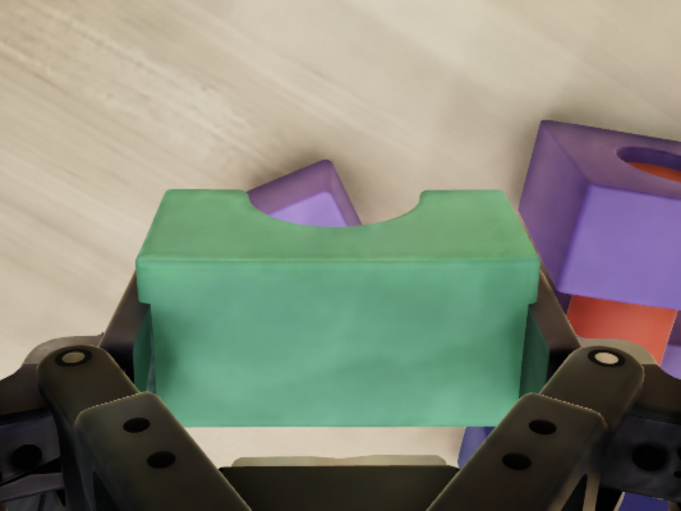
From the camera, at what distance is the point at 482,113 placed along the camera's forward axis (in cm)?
34.4

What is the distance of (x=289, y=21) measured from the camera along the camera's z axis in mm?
330

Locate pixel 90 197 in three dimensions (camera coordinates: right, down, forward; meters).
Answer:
(-0.097, -0.023, 0.356)

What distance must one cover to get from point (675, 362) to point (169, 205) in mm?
226

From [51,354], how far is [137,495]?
0.047 meters

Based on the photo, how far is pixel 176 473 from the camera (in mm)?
113

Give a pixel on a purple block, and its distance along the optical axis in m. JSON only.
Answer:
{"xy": [578, 222], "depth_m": 0.280}

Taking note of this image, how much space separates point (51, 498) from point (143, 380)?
5.217 ft

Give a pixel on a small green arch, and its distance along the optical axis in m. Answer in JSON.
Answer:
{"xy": [447, 321], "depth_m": 0.173}

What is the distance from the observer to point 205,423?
7.13 inches

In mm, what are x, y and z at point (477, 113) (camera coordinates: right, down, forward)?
(51, -53, 344)

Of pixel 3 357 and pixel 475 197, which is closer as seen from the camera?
pixel 475 197

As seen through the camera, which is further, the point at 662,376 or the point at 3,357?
the point at 3,357

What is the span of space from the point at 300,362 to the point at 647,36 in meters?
0.221

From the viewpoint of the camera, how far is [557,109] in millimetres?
343

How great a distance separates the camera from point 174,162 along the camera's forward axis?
0.350 m

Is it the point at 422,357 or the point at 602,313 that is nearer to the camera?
the point at 422,357

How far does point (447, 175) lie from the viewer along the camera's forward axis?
13.91 inches

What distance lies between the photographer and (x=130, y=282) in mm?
179
